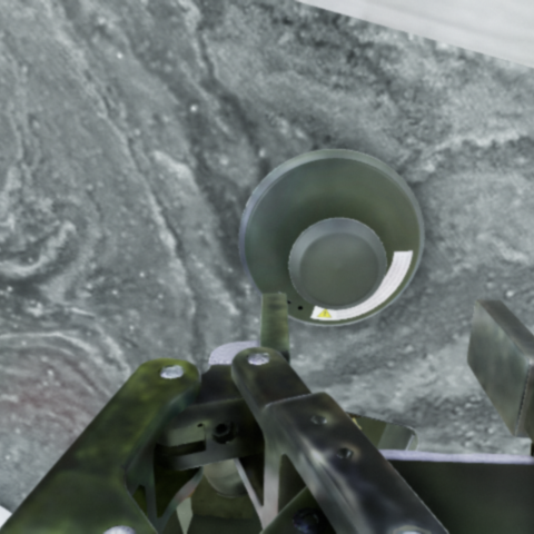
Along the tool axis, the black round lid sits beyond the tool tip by 4.7cm.
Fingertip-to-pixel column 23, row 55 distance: 18.3cm.
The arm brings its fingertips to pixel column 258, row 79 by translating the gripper 3.9cm to the left, 6.7cm up and 9.3cm forward.
